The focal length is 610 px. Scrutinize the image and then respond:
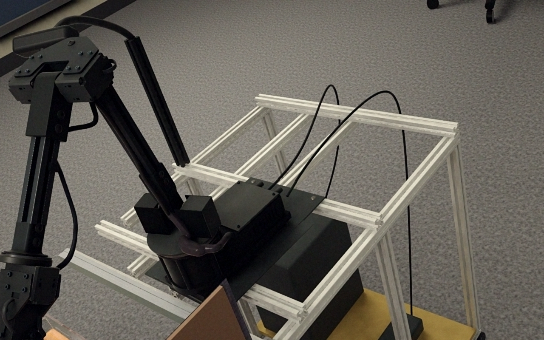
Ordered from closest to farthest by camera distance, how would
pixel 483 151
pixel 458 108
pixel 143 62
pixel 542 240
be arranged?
pixel 143 62 → pixel 542 240 → pixel 483 151 → pixel 458 108

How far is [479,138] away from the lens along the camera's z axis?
2011mm

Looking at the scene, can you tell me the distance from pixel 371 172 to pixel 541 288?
27.48 inches

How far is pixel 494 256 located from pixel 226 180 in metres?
0.845

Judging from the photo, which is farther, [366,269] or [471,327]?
[366,269]

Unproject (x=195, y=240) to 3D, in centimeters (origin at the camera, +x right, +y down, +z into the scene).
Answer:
(-10.1, 9.3, 80.4)

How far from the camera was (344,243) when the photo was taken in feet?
4.468

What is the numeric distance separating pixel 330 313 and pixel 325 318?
18 millimetres

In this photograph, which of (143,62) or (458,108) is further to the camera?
(458,108)

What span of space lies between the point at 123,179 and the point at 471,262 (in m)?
1.558

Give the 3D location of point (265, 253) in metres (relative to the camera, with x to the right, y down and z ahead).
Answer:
(-0.009, 0.121, 0.890)

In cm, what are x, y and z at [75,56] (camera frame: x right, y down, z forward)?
(-19.8, -11.4, 61.4)

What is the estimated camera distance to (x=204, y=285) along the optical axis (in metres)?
0.837

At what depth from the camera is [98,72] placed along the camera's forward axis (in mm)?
603

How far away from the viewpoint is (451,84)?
2.340m

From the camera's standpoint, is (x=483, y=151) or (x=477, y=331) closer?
(x=477, y=331)

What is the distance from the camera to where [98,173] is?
2503mm

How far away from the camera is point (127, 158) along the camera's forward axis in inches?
100.11

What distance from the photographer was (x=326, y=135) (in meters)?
2.276

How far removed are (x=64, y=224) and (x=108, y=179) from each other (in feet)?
0.907

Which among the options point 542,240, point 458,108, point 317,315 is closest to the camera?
point 317,315

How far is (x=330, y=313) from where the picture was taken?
1.373m

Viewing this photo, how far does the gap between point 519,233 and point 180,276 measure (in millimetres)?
1110
